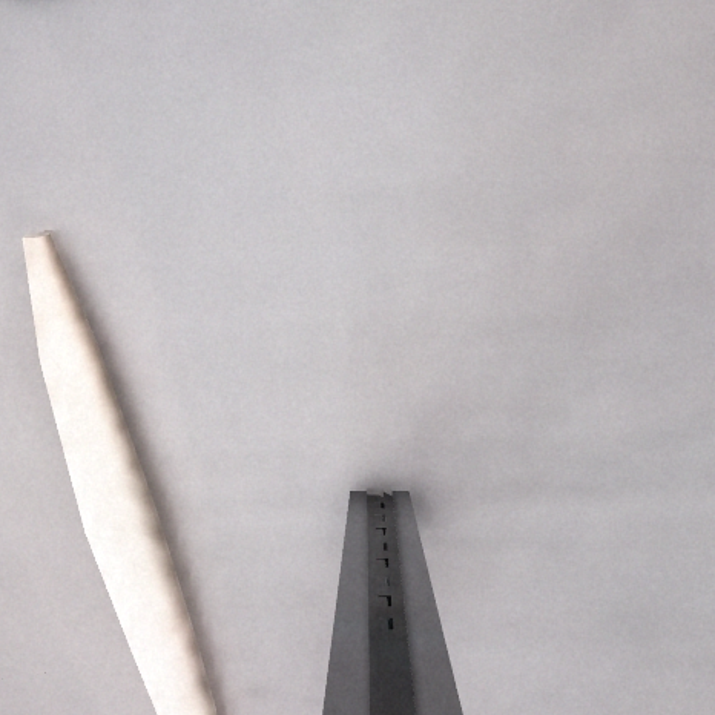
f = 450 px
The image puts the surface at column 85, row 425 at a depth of 79 mm.
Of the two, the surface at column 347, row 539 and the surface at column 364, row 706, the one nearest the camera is the surface at column 364, row 706.
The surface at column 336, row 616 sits 65 mm from the camera.
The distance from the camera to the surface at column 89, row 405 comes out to 78 mm.
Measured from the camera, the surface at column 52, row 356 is 74 mm away.
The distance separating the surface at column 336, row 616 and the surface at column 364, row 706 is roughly 13 mm.
